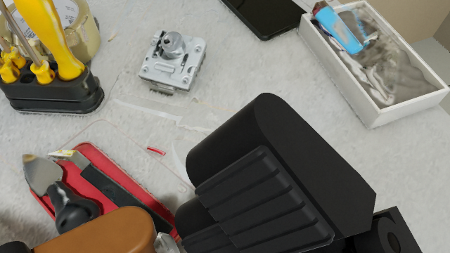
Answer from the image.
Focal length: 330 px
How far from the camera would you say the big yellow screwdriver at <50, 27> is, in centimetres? 28cm or so.
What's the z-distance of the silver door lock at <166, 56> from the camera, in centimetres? The silver door lock at <166, 56> sits about 37cm away.
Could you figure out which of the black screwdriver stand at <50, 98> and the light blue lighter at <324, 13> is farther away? The light blue lighter is the more distant one.
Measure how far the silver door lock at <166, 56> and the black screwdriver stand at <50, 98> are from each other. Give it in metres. Close to 0.13m.
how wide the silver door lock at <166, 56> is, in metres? 0.06m wide.
